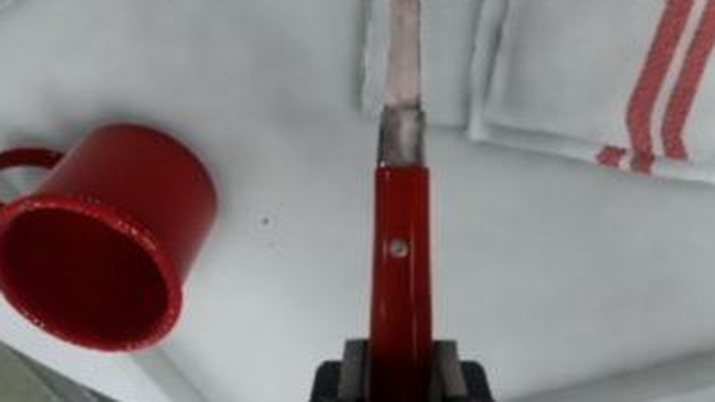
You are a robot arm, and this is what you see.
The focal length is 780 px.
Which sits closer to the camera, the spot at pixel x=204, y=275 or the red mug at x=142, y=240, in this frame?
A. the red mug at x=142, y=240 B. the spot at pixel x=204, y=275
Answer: A
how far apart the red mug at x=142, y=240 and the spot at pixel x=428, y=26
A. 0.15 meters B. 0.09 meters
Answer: A
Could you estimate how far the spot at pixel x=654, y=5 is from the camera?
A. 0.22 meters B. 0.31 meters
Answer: B
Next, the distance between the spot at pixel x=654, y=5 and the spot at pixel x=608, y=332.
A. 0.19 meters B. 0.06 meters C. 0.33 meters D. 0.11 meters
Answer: A
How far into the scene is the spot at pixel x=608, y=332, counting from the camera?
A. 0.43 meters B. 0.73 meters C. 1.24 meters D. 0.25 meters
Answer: A
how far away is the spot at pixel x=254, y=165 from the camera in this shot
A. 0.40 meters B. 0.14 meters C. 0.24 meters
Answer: A
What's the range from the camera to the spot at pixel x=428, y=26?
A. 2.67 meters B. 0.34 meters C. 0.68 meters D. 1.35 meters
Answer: B
